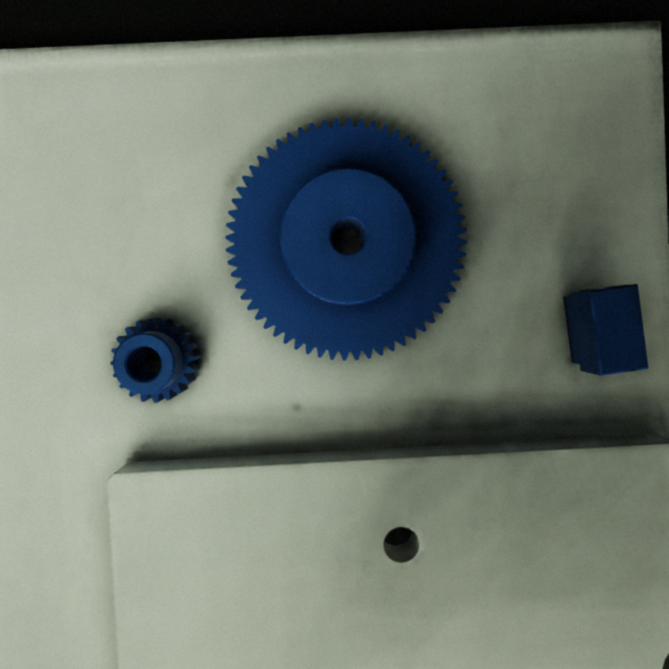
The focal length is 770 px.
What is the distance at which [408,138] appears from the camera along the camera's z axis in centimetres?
19.6

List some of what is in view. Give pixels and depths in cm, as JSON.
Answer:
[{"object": "large blue round gear", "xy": [417, 266], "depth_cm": 19.8}, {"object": "small blue gear", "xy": [139, 381], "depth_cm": 18.7}, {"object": "blue block", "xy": [598, 321], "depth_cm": 18.4}]

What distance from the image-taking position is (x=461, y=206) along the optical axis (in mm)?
197

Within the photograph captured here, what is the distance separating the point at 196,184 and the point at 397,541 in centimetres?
11.2

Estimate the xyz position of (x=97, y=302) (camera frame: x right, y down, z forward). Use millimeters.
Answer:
(-64, -9, 206)

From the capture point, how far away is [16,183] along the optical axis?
20.5 centimetres

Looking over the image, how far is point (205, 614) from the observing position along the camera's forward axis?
0.20 m

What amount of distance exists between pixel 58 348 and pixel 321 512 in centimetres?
8.3

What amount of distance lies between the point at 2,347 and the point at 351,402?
95mm

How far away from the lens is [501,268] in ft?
0.68

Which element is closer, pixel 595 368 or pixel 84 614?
pixel 595 368

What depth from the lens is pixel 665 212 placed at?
8.21 inches

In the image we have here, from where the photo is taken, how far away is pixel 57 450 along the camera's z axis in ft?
0.68

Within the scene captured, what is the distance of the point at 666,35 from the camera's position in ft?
0.70

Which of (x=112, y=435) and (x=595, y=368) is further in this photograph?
(x=112, y=435)

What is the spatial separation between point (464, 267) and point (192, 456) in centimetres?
9.0

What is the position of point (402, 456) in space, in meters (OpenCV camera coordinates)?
(0.017, 0.031, 0.198)

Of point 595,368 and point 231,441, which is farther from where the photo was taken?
point 231,441
